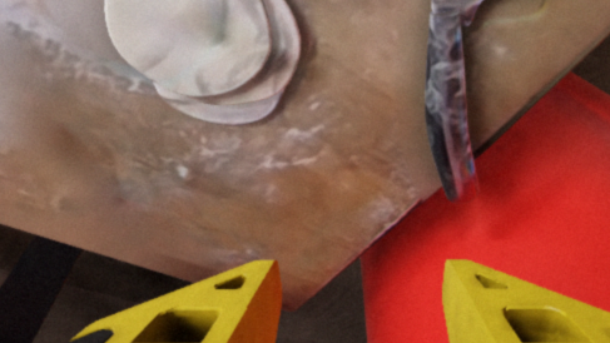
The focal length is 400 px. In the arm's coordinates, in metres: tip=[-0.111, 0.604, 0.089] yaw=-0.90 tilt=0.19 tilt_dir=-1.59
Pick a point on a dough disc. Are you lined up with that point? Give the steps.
Dough disc: at (286, 56)
Going straight down, the gripper lands at: (324, 55)
Offset right in the picture: about -0.018 m
Offset up in the picture: about 0.004 m
Picture right, in the arm's axes = (cos(yaw), sin(yaw)) = (cos(-0.90), sin(-0.90)) = (0.622, -0.783)
Picture up, in the arm's axes = (-sin(yaw), cos(yaw)) = (0.783, 0.622)
Move = offset right * picture right + offset up * picture up = -0.018 * (0.622, -0.783) + 0.004 * (0.783, 0.622) = (-0.008, 0.017) m
Target = tip + move = (-0.111, 0.604) + (-0.008, 0.017) = (-0.119, 0.621) m
Length of the move = sqrt((-0.008)^2 + 0.017^2) = 0.019 m
Lined up (within 0.02 m)? 0.019 < 0.02, so yes
